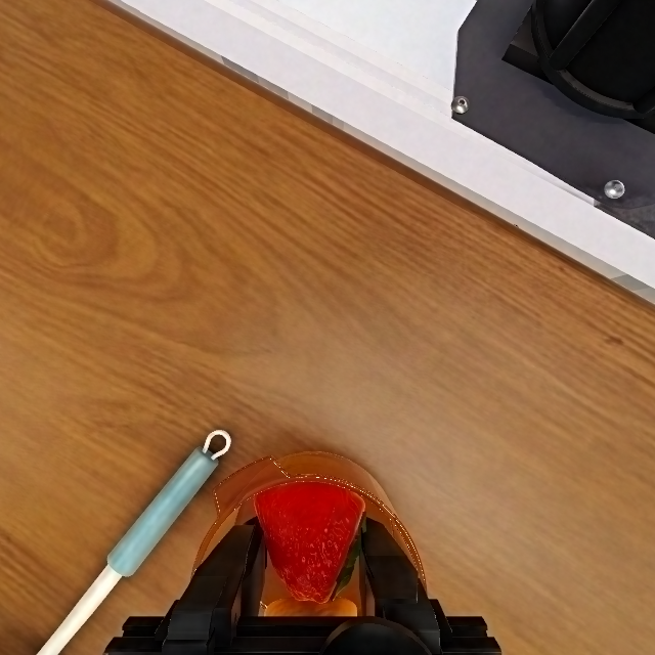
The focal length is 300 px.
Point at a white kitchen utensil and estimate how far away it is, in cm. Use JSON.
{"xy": [163, 516], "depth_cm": 13.4}
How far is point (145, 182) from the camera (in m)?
0.164
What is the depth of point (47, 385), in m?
0.155
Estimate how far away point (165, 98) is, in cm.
16.7
